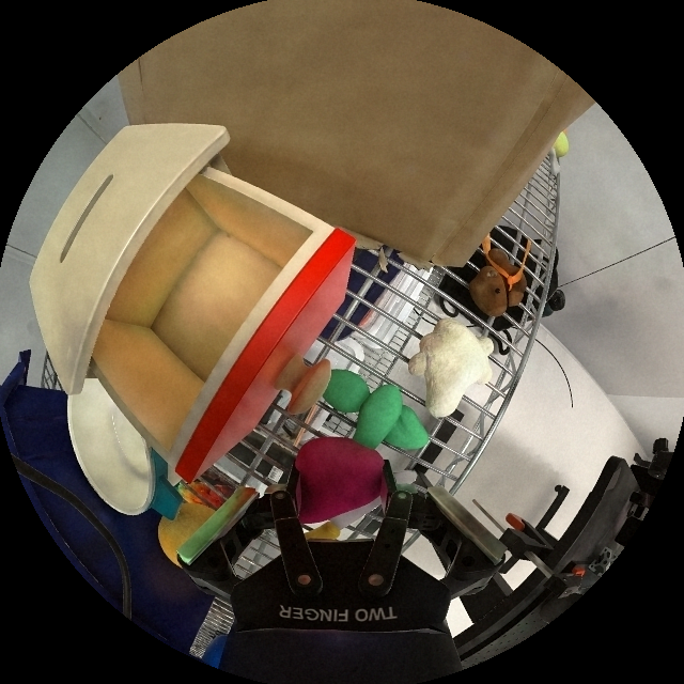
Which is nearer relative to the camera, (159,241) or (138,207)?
(138,207)

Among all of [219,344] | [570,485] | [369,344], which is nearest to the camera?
[219,344]

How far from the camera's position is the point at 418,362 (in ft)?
0.50

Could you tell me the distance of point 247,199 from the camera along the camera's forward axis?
3.22 inches

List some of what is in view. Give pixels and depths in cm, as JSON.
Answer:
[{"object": "open box", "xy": [171, 279], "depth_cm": 15.0}, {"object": "white plush toy", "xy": [442, 353], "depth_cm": 14.4}, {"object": "brown plush animal", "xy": [486, 290], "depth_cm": 15.3}]

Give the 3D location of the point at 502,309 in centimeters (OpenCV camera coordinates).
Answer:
(12.0, -2.4, 15.1)

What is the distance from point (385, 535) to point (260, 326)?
0.320ft

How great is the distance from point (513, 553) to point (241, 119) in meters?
0.51

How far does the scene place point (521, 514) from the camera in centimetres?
81.1

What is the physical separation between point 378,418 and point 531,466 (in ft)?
4.29

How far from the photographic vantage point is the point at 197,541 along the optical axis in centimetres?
6.3

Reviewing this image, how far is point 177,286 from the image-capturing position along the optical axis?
15.8 centimetres

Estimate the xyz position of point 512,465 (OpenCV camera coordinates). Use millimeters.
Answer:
(817, 592, 846)

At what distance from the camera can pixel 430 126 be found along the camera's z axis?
77mm

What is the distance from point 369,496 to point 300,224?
6.12 inches

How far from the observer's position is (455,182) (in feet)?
0.33

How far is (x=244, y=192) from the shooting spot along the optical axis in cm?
7.9

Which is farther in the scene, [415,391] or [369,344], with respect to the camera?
[415,391]
